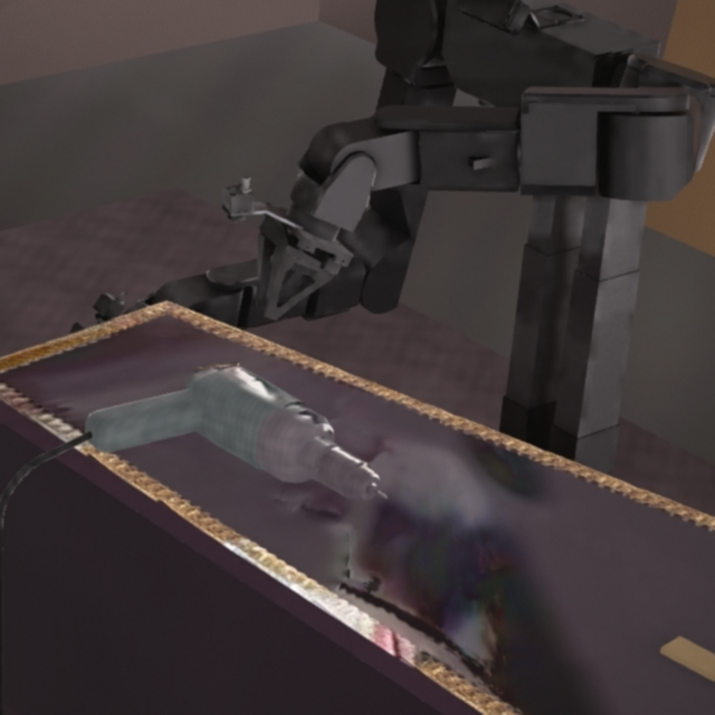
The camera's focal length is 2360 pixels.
Operator: Is it the case that the spot at pixel (187, 364) lies farther from the camera than the spot at pixel (639, 620)? Write 1 for yes and 0 for no.
Robot: 1
Operator: For the spot at pixel (487, 687) and the spot at pixel (381, 440), whose distance to the camera is larger?
Robot: the spot at pixel (381, 440)
Operator: Q: distance between the power drill near (267, 444) and the spot at pixel (663, 532)? I need it in m. Roughly is fine.
Robot: 0.4 m
Operator: In the actual world, the spot at pixel (639, 620) is how far from the spot at pixel (381, 440)? I need it in m. Roughly is fine.
Robot: 0.4 m
Operator: What's the distance to the power drill near (267, 444) from the camera position? I need it in m. Roughly is fine.
Robot: 2.2 m
Operator: Give me the range from the camera to the spot at pixel (663, 532). I need it in m. Roughly is fine.
Robot: 2.2 m
